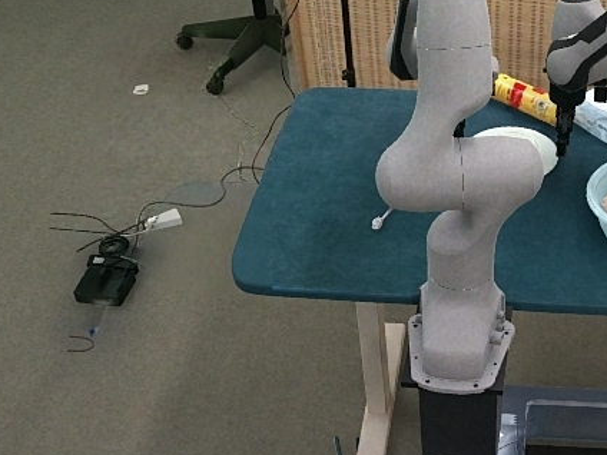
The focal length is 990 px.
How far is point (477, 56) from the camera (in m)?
1.42
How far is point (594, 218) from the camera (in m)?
1.96
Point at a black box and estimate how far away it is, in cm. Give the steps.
Position in the image: (103, 286)
Opposite edges: (77, 283), (131, 289)
Size in pixels = √((131 − 77)² + (289 − 283)²) = 54 px
Real size ≈ 15.8 cm
Depth = focal length × real size ÷ size in pixels = 990 × 15.8 ÷ 54 = 289.7 cm
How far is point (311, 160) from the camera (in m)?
2.13
